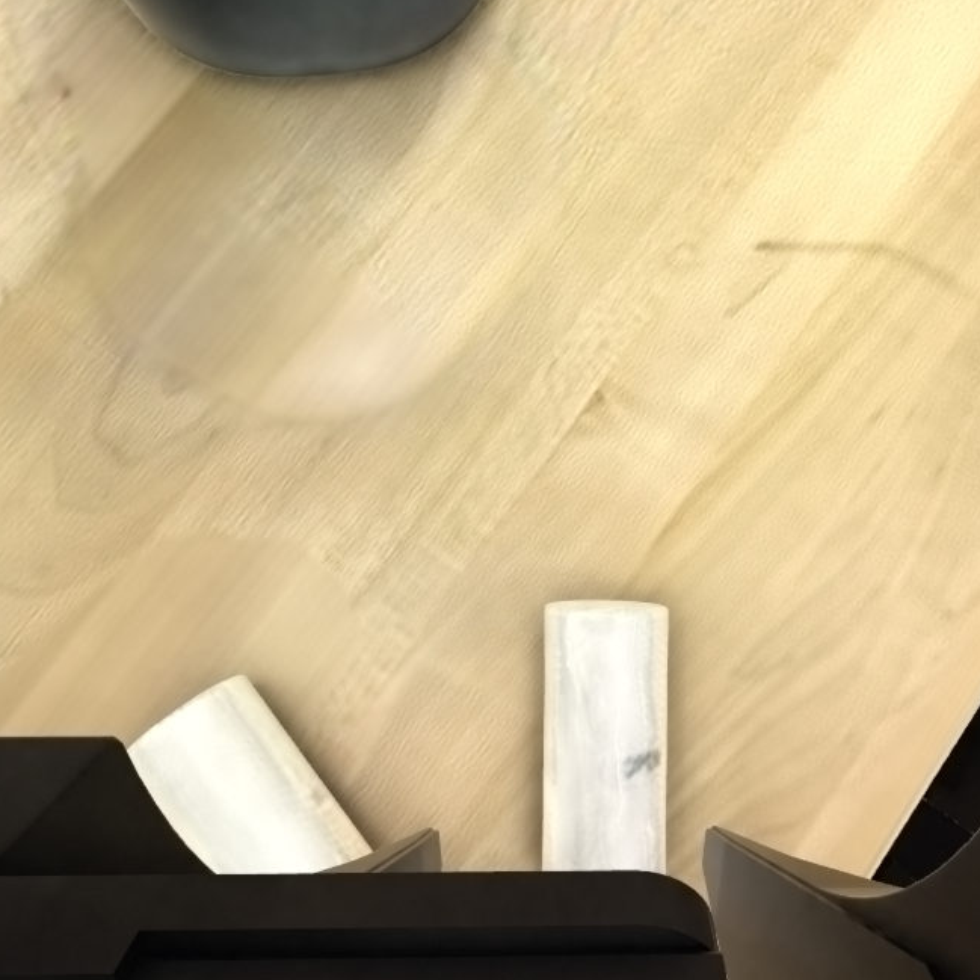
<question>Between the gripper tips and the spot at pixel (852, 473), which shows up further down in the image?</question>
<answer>the gripper tips</answer>
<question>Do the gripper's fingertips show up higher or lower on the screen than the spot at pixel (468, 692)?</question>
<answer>lower</answer>
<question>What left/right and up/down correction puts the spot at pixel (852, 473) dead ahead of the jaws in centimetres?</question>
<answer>8.8 right; 5.2 up</answer>
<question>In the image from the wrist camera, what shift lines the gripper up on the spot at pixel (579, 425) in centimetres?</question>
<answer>0.3 right; 6.5 up</answer>
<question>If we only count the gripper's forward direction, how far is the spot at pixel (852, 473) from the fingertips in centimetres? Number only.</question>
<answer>8.7</answer>
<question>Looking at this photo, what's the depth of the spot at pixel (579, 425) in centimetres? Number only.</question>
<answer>21.0</answer>
